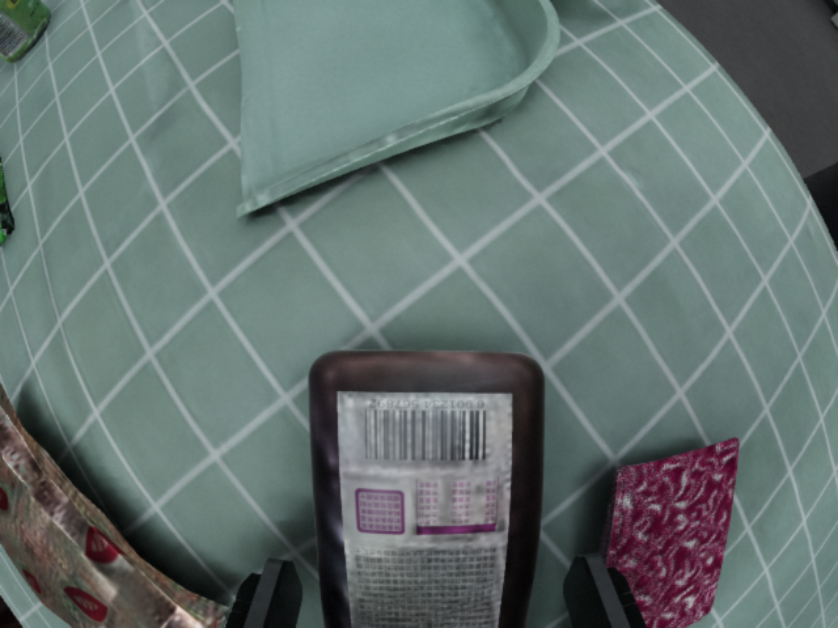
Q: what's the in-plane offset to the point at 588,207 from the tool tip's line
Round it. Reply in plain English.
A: To point right at the point at 588,207, I need to shift 0.06 m right and 0.10 m up.
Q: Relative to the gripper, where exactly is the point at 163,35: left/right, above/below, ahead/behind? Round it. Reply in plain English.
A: From the current fingertip position, the point at 163,35 is reached by moving 0.14 m left, 0.21 m up and 0.11 m forward.
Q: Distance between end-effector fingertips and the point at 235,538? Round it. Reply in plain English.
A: Straight-line range from the fingertips to the point at 235,538: 0.08 m.
